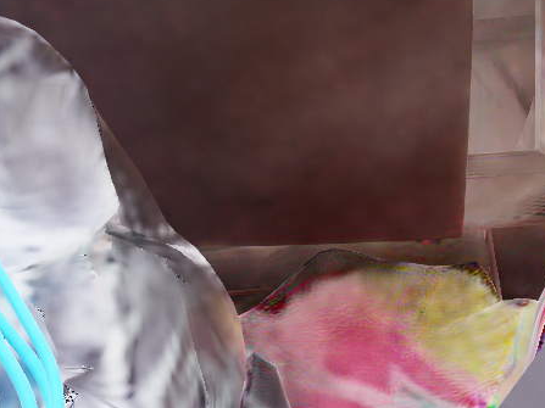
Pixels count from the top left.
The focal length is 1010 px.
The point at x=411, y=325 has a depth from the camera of 68.6 cm.
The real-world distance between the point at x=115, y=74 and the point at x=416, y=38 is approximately 17.3 cm.
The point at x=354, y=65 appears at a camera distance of 58.0 cm.
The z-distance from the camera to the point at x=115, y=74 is 58.4 cm.
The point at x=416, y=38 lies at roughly 56.8 cm from the camera.
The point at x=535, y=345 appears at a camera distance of 55.2 cm.
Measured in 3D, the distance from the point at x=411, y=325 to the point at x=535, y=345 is 14.2 cm.
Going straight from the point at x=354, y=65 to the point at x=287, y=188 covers 10.8 cm.
